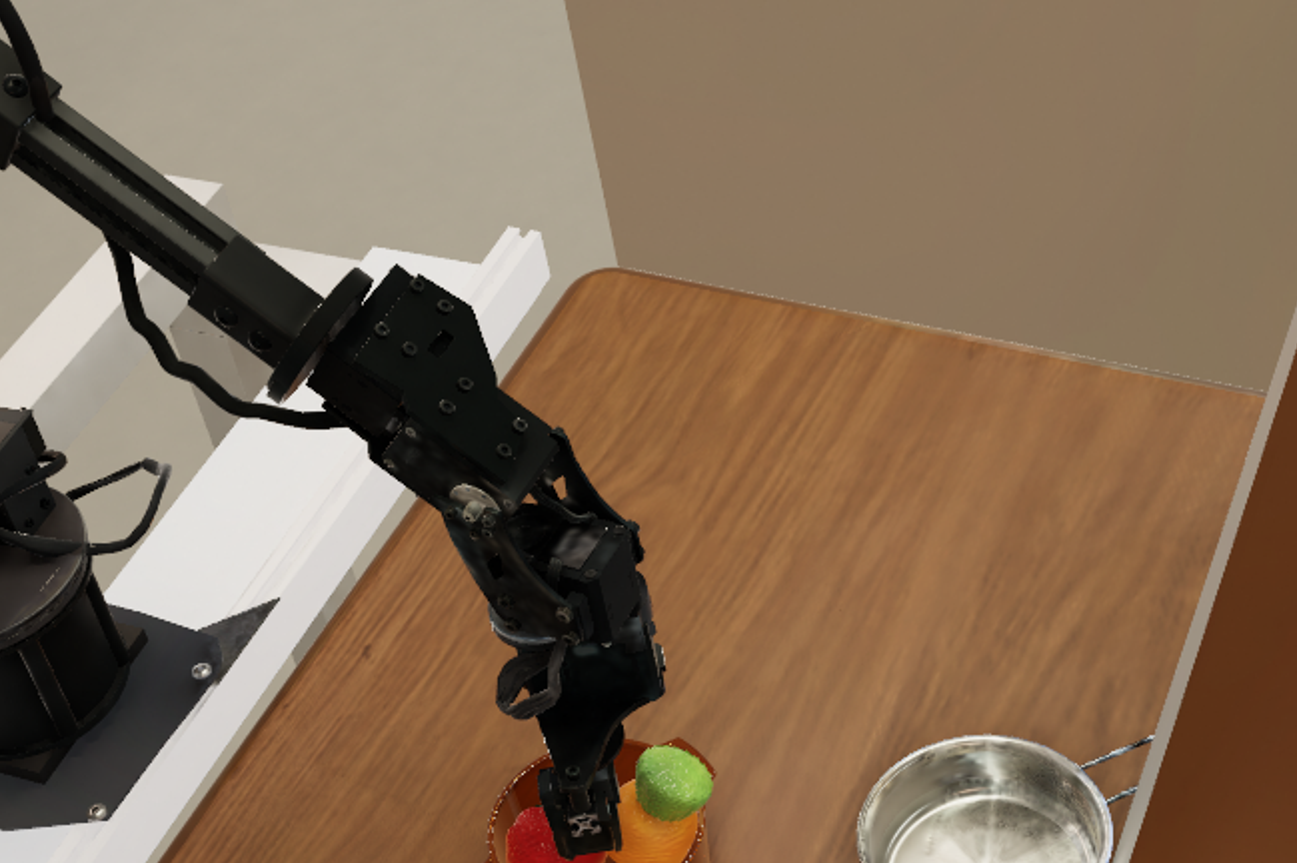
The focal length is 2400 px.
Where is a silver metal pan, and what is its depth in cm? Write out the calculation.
Pixel: (1022, 824)
Opposite edges: (857, 849), (1110, 849)
Span in pixels = 1110 - 857 = 253 px
True span: about 9.5 cm
Depth = focal length * true span / span in pixels = 2400 * 9.5 / 253 = 90.1 cm
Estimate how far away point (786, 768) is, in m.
0.990
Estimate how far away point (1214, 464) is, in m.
1.077
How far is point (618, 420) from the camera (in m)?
1.160
